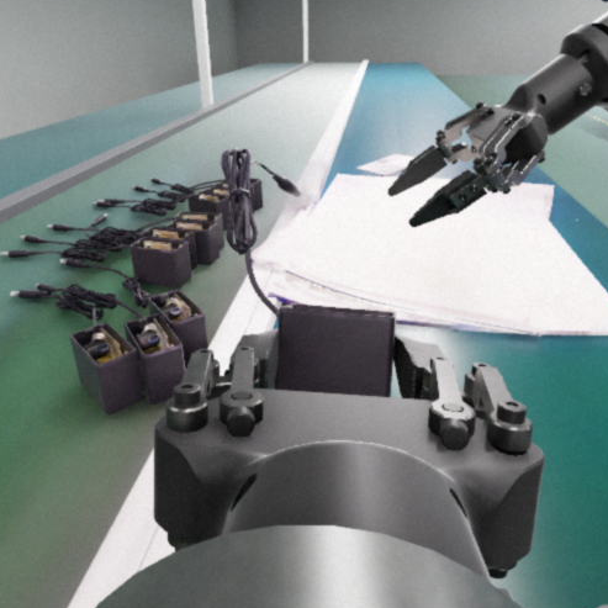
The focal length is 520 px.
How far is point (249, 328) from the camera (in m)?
0.404
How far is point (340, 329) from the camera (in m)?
0.219
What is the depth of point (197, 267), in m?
0.551
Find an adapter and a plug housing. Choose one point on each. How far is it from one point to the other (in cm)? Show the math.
Adapter: at (204, 243), depth ~ 53.9 cm
Plug housing: at (115, 370), depth ~ 32.8 cm
Gap across the image ~ 9.1 cm
Depth gap = 53.9 - 32.8 = 21.1 cm
Total distance = sqrt(gap across the image**2 + depth gap**2) = sqrt(9.1**2 + 21.1**2) = 23.0 cm
